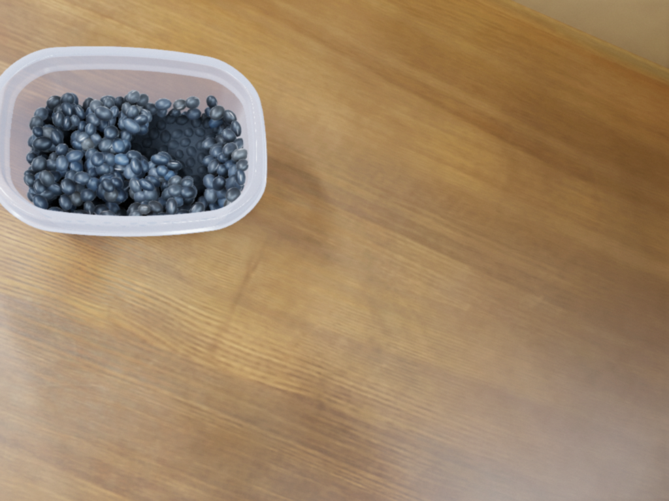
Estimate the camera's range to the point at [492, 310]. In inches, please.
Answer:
19.5 inches.
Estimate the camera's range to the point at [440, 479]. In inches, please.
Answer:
17.7 inches.
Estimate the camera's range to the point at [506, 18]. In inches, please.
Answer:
22.6 inches.
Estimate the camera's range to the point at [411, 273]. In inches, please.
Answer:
19.2 inches.
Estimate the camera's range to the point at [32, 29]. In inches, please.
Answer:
18.4 inches.
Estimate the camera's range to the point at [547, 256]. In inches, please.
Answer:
20.4 inches.
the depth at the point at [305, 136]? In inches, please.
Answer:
19.5 inches.
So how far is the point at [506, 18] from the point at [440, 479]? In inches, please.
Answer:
15.8 inches.
